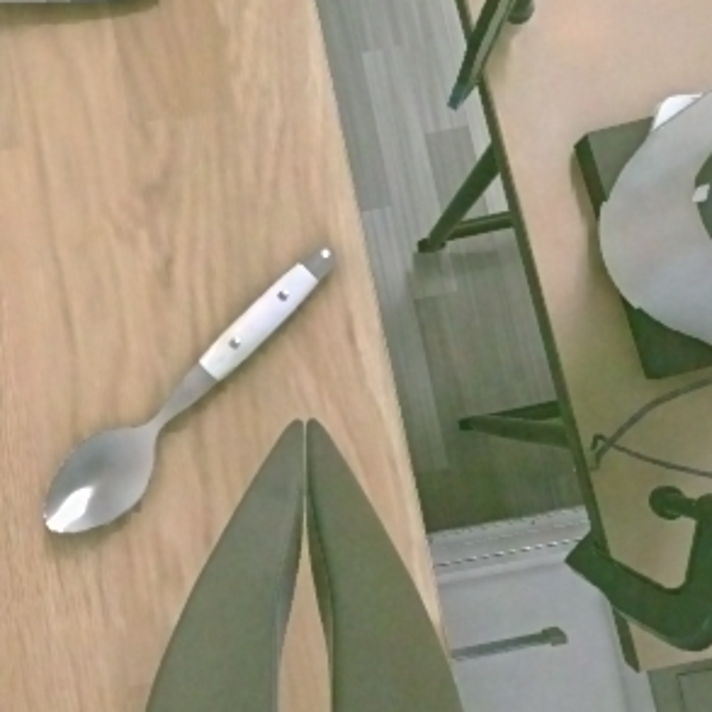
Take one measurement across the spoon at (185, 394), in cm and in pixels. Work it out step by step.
Actual span ≈ 17.0 cm
Opposite edges: (51, 529), (332, 248)
Span in the image = √((332 - 51)² + (529 - 248)²) = 397 px
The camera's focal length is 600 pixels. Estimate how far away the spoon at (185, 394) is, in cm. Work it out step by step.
Distance from the camera = focal length × actual span / span in the image = 600 × 17.0 / 397 = 25.7 cm
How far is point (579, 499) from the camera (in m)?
1.15
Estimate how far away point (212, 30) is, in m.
0.29
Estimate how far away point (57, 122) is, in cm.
28.6
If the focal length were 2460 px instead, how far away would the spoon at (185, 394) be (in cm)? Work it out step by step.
Distance from the camera = focal length × actual span / span in the image = 2460 × 17.0 / 397 = 105.3 cm
